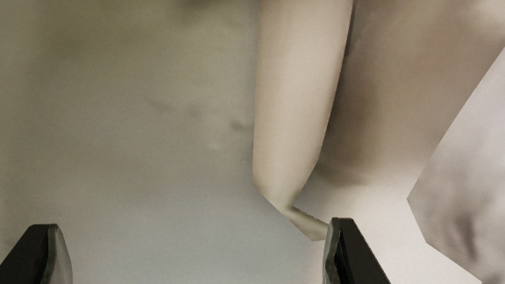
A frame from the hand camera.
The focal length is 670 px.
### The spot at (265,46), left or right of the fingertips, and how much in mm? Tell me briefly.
12 millimeters right to line up with the spot at (265,46).

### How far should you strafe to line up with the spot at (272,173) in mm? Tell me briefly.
That's 15 millimeters right.

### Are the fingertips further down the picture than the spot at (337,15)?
Yes.

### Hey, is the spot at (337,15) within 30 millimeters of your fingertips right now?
No.

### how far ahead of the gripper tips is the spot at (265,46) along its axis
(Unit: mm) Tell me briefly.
About 47 millimeters, forward only.

